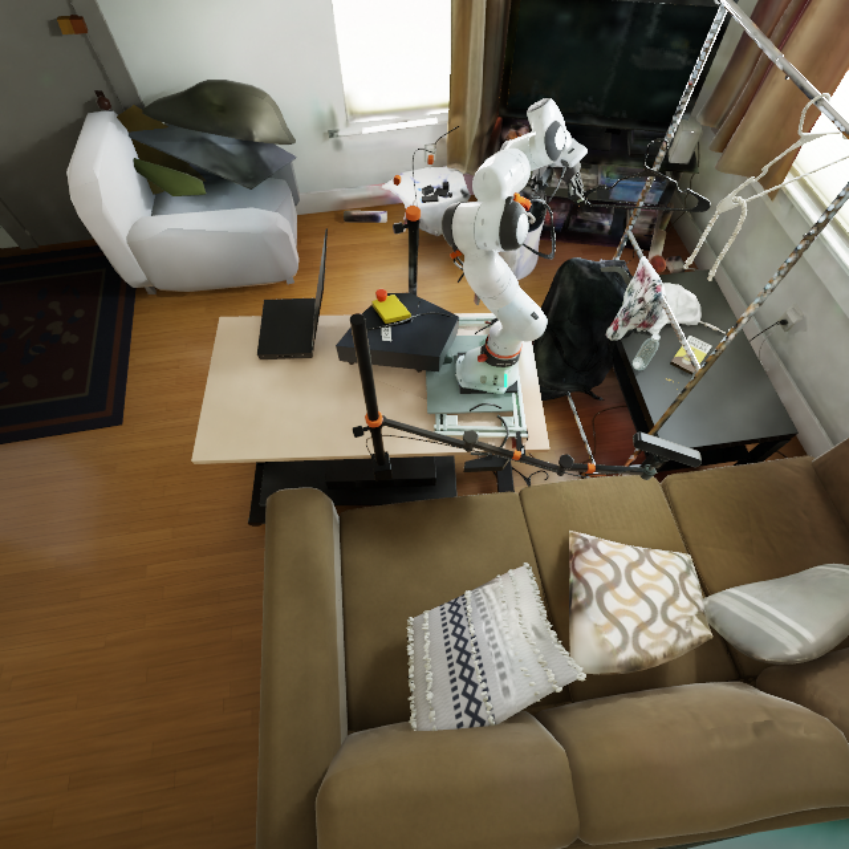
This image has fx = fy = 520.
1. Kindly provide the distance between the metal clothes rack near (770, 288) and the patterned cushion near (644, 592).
about 0.95 meters
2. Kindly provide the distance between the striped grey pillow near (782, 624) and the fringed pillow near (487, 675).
about 0.91 meters
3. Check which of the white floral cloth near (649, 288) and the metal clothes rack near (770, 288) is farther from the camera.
the white floral cloth
